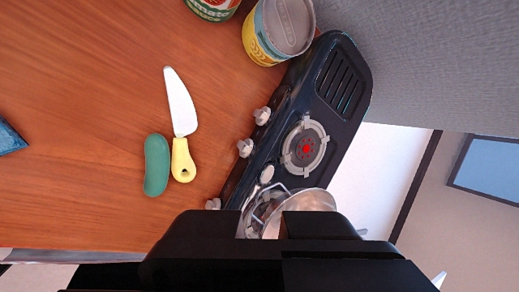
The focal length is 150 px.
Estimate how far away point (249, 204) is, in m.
0.20
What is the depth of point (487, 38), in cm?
16.2
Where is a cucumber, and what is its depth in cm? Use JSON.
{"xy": [152, 146], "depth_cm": 15.9}
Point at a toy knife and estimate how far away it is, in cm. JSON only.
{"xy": [179, 101], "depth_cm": 17.5}
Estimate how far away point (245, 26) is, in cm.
17.9
